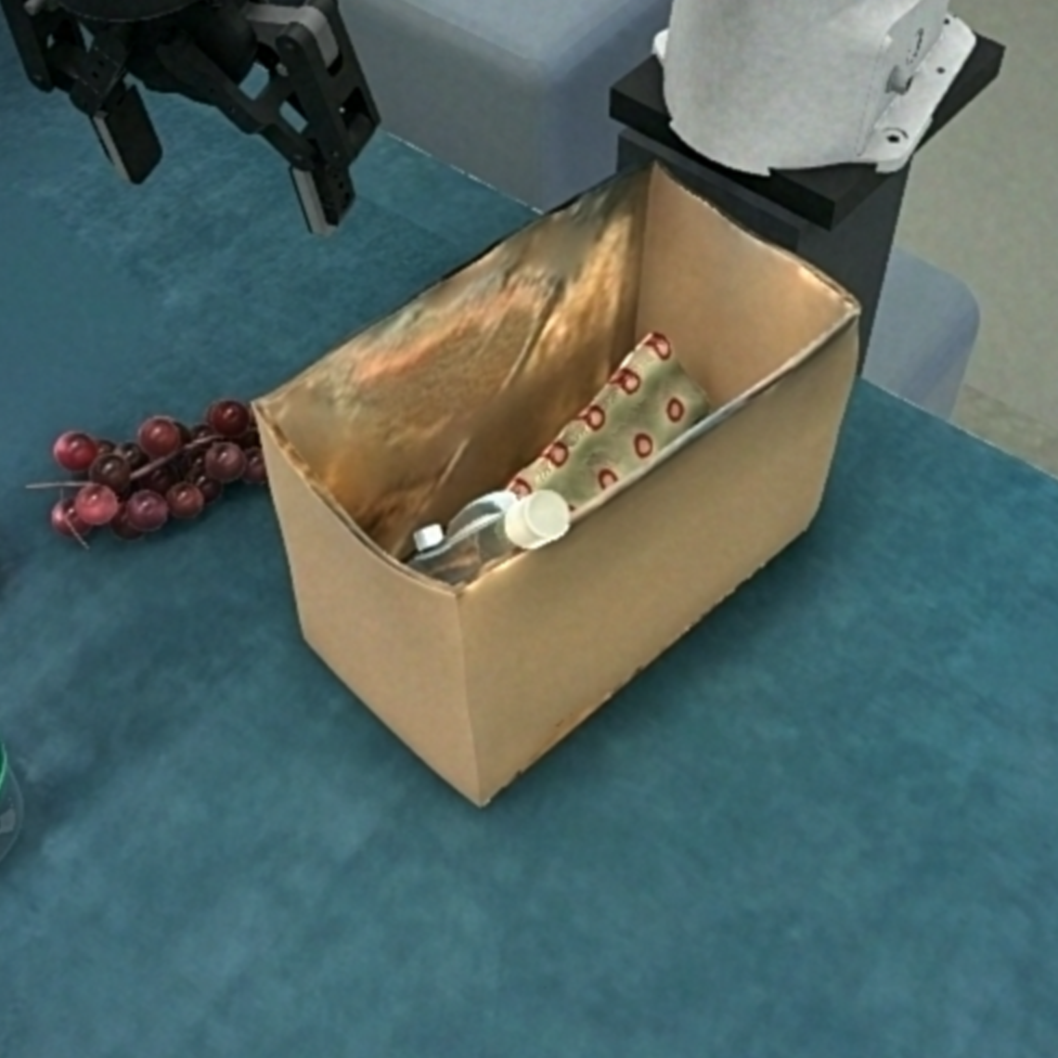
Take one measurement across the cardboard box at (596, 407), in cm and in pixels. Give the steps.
Real size ~ 28.2 cm
Endpoints: (314, 649), (782, 248)
Size in pixels = sqrt((782 - 314)**2 + (649 - 248)**2) = 616 px
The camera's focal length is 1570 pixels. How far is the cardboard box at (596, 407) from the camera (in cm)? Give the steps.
Distance from the camera = focal length * real size / size in pixels = 1570 * 28.2 / 616 = 71.9 cm
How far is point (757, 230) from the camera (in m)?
0.97
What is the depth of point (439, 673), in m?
0.64
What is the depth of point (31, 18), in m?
0.59
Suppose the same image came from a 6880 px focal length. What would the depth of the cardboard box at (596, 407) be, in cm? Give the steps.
Distance from the camera = focal length * real size / size in pixels = 6880 * 28.2 / 616 = 315.0 cm
